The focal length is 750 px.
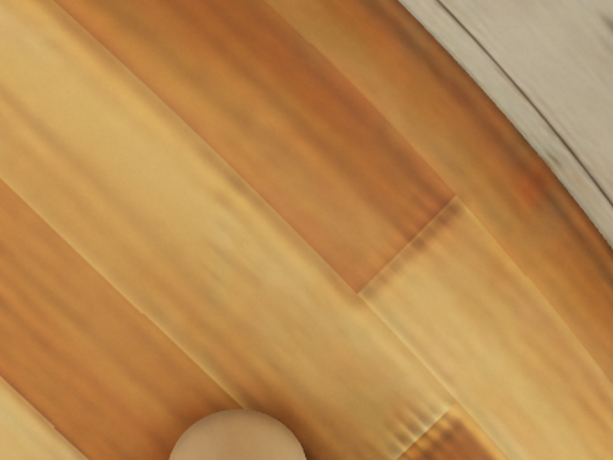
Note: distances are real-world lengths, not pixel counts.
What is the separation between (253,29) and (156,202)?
3.8cm

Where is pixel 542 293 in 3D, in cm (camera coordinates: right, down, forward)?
(4.9, 1.2, 14.8)

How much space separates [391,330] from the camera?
0.475 ft

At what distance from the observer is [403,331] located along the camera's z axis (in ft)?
0.476

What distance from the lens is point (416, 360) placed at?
14.6 cm

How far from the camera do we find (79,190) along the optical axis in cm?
13.5

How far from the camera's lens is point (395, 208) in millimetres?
143

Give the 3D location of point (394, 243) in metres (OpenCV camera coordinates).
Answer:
(0.017, 0.002, 0.144)

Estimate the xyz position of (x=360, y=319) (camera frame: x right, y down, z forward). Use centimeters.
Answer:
(1.1, 1.7, 14.4)

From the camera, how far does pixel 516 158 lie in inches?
5.74

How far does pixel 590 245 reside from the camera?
149mm

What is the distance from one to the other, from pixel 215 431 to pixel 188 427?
1.4 centimetres

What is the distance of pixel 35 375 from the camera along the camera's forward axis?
136mm

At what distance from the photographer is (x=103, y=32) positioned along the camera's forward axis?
134 mm
